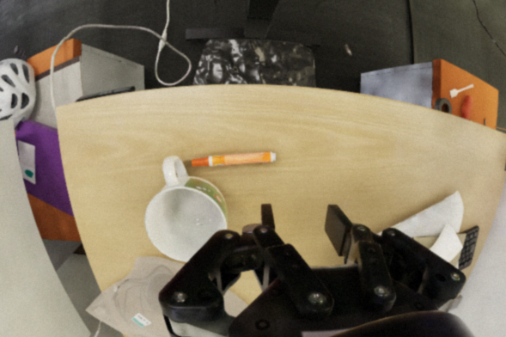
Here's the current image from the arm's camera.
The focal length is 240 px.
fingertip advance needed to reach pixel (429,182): 0.241 m
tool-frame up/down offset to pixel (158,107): 0.084 m up
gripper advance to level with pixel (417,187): 0.239 m
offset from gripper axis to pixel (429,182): 0.350 m right, 0.043 m down
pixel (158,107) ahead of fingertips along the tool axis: 0.208 m
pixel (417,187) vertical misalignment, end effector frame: 0.055 m down
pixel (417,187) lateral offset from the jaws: 0.315 m right
